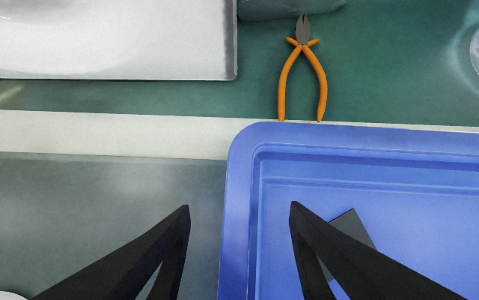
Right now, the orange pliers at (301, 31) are seventeen centimetres from the gripper tips.
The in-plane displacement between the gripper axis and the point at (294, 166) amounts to three centimetres to the right and one centimetre up.
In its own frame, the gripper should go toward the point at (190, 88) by four centimetres to the left and five centimetres up.
